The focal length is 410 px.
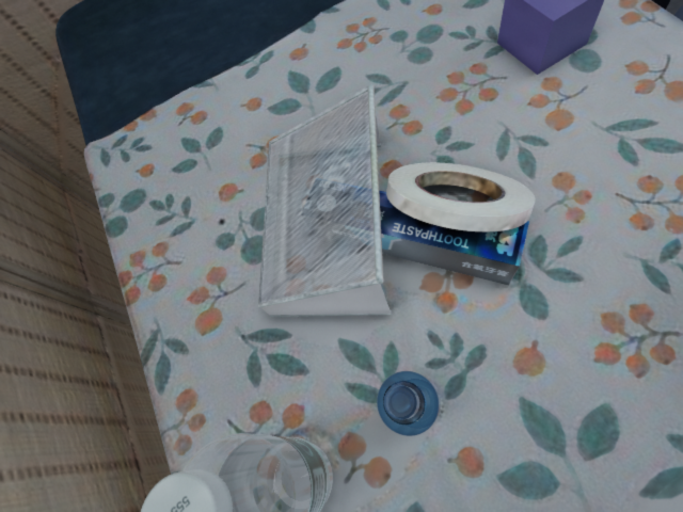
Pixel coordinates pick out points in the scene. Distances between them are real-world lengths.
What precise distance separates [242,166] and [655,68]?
0.481 meters

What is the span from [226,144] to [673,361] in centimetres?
51.7

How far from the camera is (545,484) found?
0.325 metres

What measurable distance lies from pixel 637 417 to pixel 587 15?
402 millimetres

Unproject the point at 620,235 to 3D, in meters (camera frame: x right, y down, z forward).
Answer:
(0.264, -0.020, 0.389)

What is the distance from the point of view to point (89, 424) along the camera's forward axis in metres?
0.550

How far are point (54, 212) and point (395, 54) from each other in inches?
32.35

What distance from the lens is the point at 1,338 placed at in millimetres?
515

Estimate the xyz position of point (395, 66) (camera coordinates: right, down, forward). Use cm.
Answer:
(6.9, -24.2, 52.6)

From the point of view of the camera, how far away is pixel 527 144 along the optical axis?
1.463 ft

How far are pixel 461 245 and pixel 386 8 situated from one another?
39.8 cm

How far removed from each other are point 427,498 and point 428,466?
2.4 cm

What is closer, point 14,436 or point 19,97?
point 14,436

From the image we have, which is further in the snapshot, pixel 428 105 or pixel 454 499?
pixel 428 105

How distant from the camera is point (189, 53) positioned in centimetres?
61.5

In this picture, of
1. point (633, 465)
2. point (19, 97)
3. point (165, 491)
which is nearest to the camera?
point (165, 491)

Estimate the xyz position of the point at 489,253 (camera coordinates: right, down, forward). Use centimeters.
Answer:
(12.7, -0.2, 35.3)

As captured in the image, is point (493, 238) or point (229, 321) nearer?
point (493, 238)

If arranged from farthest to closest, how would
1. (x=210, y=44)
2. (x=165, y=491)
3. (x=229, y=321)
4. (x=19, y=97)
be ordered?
(x=19, y=97)
(x=210, y=44)
(x=229, y=321)
(x=165, y=491)

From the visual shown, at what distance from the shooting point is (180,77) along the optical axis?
1.961 ft

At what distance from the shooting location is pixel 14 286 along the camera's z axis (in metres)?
0.604

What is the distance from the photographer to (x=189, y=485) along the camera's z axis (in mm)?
163

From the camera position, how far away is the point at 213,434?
15.31 inches
